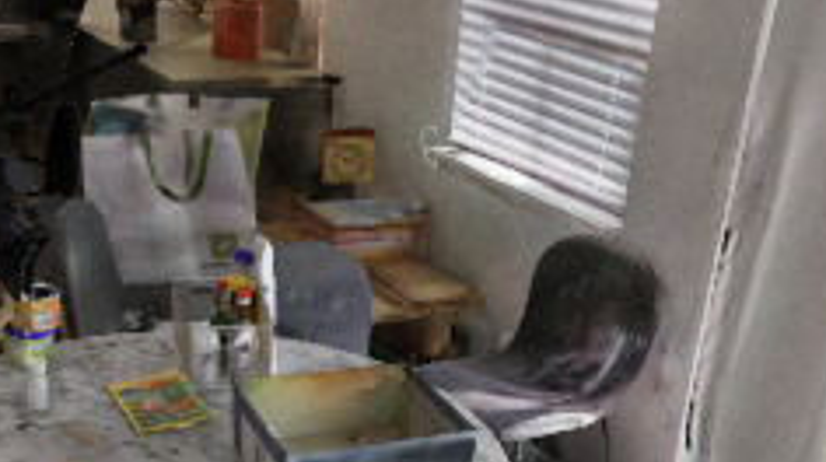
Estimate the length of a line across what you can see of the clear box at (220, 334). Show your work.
Physical size ≈ 18.6 cm
Opposite edges: (175, 334), (273, 334)
Apparent size = 273 − 175 = 98 px
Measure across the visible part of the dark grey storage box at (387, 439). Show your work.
Physical size ≈ 37.9 cm
Opposite edges: (238, 453), (479, 431)
Apparent size = √((479 − 238)² + (453 − 431)²) = 242 px
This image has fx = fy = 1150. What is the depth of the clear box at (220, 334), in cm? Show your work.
Depth = focal length × physical size ÷ apparent size = 1150 × 18.6 ÷ 98 = 218.3 cm
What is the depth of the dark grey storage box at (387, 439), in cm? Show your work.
Depth = focal length × physical size ÷ apparent size = 1150 × 37.9 ÷ 242 = 180.1 cm
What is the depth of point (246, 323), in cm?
204.0
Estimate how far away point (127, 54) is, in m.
2.268
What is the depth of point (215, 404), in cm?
201.0
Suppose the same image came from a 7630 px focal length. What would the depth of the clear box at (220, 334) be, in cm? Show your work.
Depth = focal length × physical size ÷ apparent size = 7630 × 18.6 ÷ 98 = 1448.1 cm
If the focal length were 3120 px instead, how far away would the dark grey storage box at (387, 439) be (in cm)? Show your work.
Depth = focal length × physical size ÷ apparent size = 3120 × 37.9 ÷ 242 = 488.6 cm
